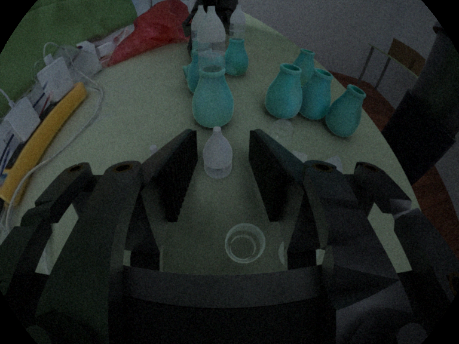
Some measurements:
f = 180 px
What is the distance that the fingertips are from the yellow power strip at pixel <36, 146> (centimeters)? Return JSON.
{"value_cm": 23.2}
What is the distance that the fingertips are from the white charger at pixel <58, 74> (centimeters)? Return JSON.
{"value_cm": 26.6}
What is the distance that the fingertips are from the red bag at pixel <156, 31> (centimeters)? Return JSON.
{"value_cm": 38.2}
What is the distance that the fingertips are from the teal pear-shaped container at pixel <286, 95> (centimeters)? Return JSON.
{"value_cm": 8.0}
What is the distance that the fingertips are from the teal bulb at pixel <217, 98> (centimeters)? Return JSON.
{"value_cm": 4.3}
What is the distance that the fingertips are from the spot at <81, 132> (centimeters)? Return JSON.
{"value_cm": 17.6}
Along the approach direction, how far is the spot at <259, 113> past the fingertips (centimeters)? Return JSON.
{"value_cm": 7.0}
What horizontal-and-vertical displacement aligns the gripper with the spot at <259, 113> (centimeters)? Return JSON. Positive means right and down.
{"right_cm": 3.6, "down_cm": -1.4}
